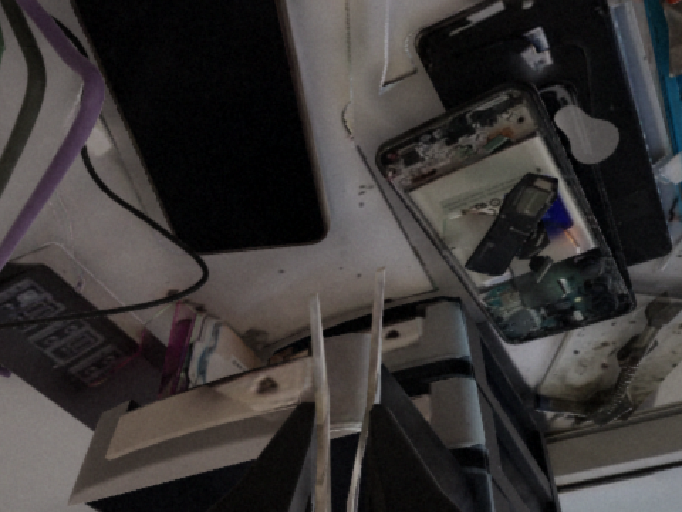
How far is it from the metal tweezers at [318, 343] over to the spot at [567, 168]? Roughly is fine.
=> 22 cm
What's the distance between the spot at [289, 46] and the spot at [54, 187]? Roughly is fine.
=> 10 cm
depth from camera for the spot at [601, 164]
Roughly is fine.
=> 29 cm
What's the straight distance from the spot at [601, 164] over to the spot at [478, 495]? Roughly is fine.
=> 16 cm
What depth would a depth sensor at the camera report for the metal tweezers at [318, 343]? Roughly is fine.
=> 9 cm
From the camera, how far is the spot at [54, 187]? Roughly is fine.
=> 22 cm
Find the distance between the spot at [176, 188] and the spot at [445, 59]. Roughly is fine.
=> 14 cm
